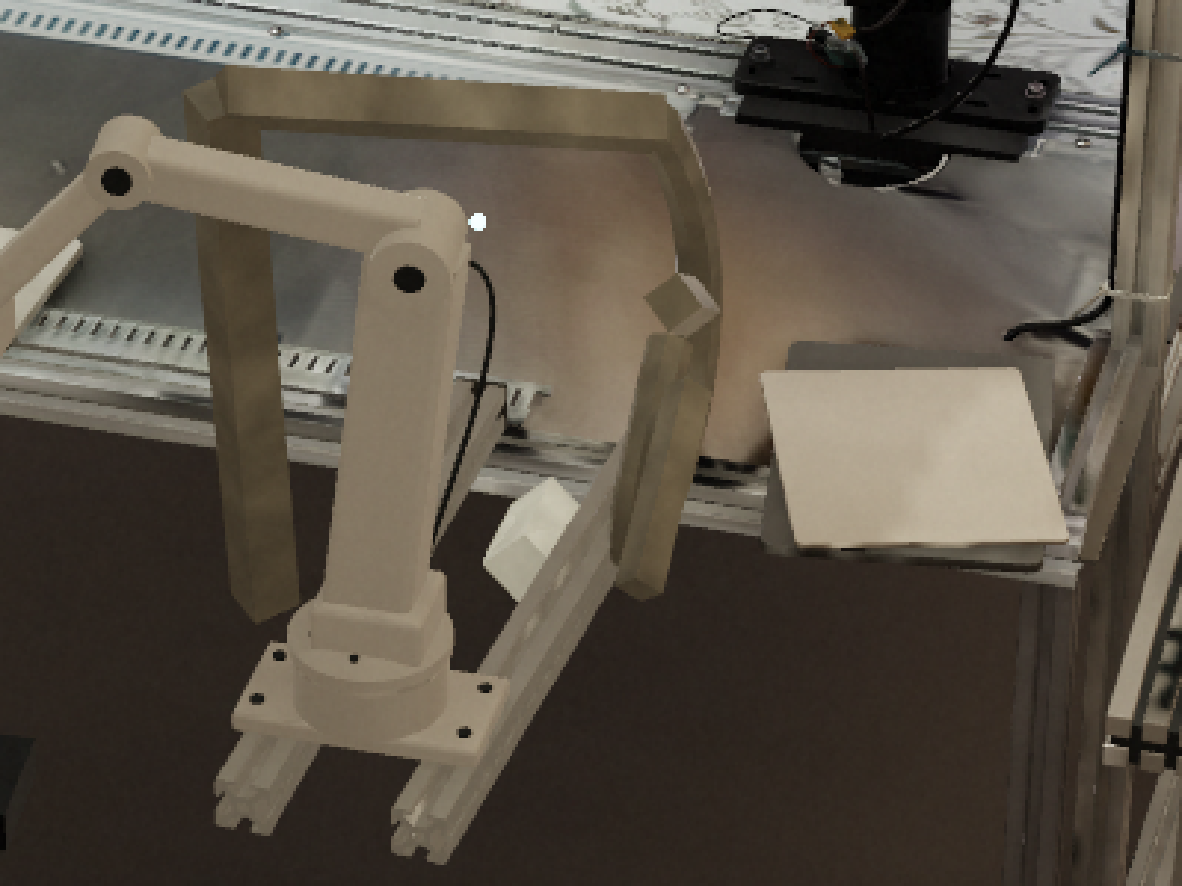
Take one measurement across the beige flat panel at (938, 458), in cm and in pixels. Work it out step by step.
True span ≈ 15.5 cm
Edge pixels: (773, 447), (1048, 466)
Span in pixels = √((1048 − 773)² + (466 − 447)²) = 276 px
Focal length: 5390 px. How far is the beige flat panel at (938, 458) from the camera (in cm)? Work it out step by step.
Depth = focal length × true span / span in pixels = 5390 × 15.5 / 276 = 302.7 cm
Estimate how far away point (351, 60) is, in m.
3.472
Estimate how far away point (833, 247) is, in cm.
327.6
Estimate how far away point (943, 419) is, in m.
3.079
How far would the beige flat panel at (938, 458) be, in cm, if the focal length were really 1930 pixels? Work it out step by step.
Depth = focal length × true span / span in pixels = 1930 × 15.5 / 276 = 108.4 cm
